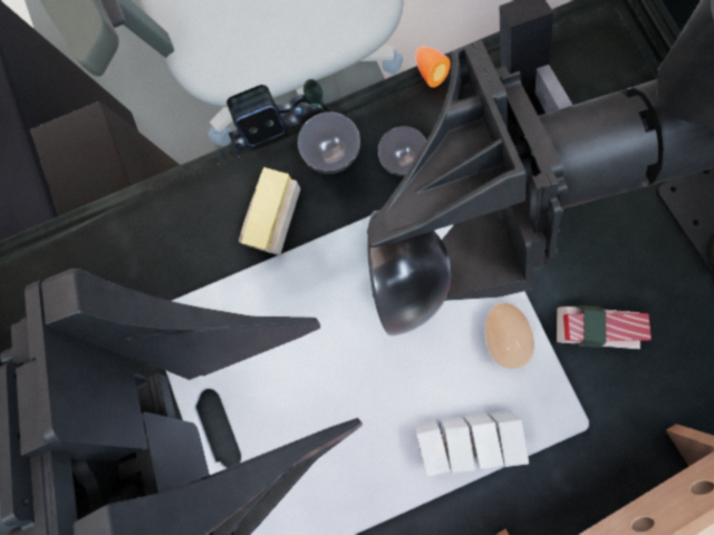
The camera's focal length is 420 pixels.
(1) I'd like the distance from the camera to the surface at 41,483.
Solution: The estimated depth of the surface at 41,483 from the camera is 13.1 cm.
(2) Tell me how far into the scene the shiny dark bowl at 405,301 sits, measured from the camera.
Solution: From the viewpoint of this photo, the shiny dark bowl at 405,301 is 21.7 cm away.
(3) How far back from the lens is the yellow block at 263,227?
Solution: The z-distance from the camera to the yellow block at 263,227 is 41.3 cm.
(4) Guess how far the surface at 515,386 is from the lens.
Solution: The estimated depth of the surface at 515,386 from the camera is 40.1 cm.
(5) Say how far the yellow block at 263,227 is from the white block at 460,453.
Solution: Measured point to point, the yellow block at 263,227 and the white block at 460,453 are 27.2 cm apart.
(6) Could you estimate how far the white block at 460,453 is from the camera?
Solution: From the lens, the white block at 460,453 is about 36.1 cm away.
